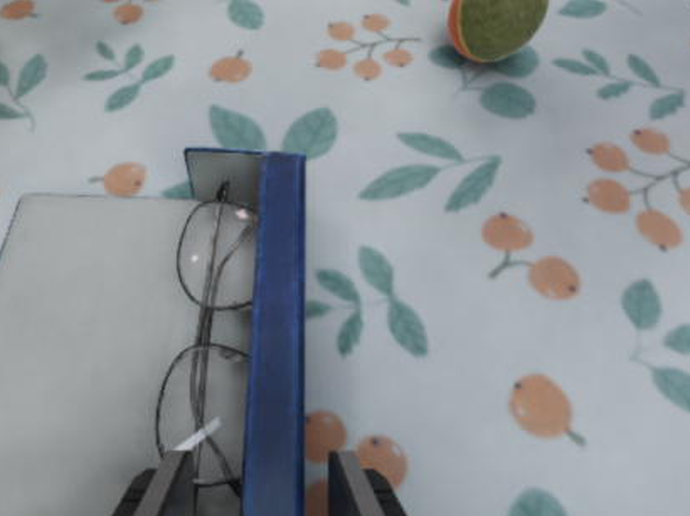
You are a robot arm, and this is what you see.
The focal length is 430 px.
the spot at pixel x=24, y=252 depth (from camera): 17 cm.
which farther the spot at pixel x=583, y=471 vs the spot at pixel x=551, y=108: The spot at pixel x=551, y=108.
the spot at pixel x=384, y=165 to the spot at pixel x=551, y=108 straight line: 11 cm.
far object the spot at pixel x=355, y=160 vs the spot at pixel x=17, y=261: The spot at pixel x=355, y=160.
3D dist the spot at pixel x=583, y=471 to the spot at pixel x=556, y=352: 5 cm.
farther from camera (the spot at pixel x=556, y=352 vs the spot at pixel x=384, y=165): The spot at pixel x=384, y=165.
line length the spot at pixel x=17, y=261 to the spot at pixel x=355, y=160: 17 cm.
